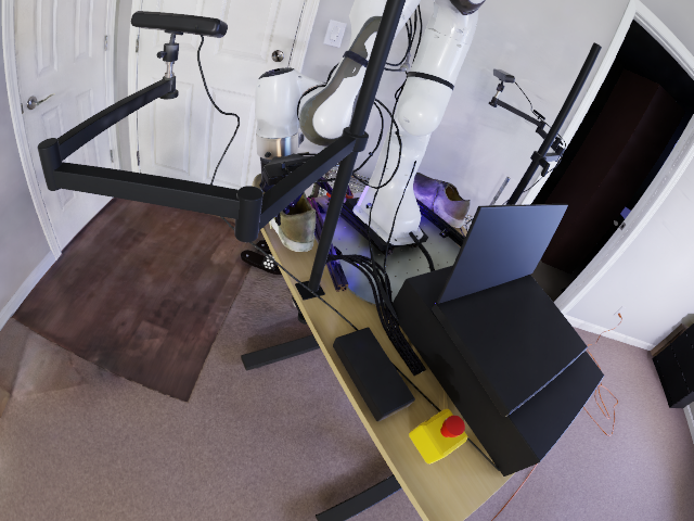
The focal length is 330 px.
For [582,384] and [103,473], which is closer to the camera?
[582,384]

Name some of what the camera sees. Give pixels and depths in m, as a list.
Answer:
- power adapter brick (361, 352): 0.623 m
- open laptop (472, 304): 0.644 m
- light switch (328, 41): 1.287 m

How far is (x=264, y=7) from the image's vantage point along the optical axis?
120.1cm

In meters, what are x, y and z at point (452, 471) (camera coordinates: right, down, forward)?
(0.197, 0.393, 0.513)

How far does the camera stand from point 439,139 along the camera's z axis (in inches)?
60.88

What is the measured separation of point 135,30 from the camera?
1.25m

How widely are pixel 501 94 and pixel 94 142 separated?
7.392 feet

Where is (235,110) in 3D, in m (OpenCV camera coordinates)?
(-0.589, -0.795, 1.576)

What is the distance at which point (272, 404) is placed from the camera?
1327 millimetres

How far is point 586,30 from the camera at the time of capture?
1004 mm

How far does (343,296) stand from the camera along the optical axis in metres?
0.76

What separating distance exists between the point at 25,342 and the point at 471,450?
1.88 m

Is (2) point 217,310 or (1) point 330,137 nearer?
(1) point 330,137

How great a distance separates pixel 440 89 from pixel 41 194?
187.5 centimetres

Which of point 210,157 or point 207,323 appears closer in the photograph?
point 207,323

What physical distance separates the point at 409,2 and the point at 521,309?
2.210 ft

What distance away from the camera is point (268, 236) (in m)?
0.83

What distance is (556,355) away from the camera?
60.0 cm
